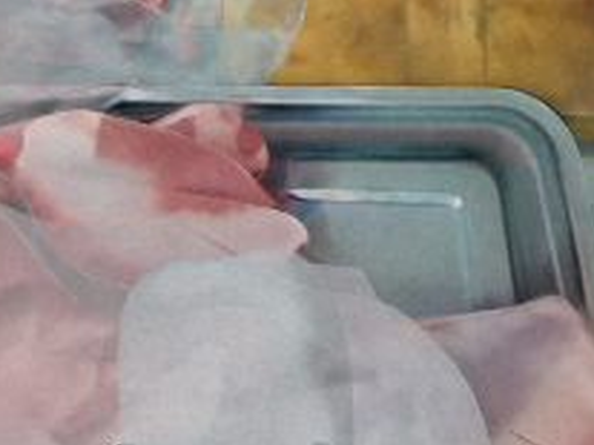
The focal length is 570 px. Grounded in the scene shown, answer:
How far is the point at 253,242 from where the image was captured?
23.9cm

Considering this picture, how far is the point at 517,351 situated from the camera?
0.247 metres

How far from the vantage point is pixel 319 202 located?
0.296 m

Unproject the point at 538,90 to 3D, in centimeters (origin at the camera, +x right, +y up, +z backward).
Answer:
(12.2, 7.1, -29.6)

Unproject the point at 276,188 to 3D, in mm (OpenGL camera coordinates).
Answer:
(-12, 21, -300)

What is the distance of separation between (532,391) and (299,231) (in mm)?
107

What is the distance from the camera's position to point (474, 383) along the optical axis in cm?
23.9

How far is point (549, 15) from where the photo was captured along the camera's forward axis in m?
0.309

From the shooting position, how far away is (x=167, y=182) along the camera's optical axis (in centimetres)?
24.1

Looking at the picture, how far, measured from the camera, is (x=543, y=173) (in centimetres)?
28.0

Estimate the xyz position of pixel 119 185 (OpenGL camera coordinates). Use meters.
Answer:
(-0.076, 0.018, -0.236)

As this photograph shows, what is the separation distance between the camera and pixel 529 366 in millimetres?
242

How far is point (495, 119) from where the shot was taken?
28.6cm
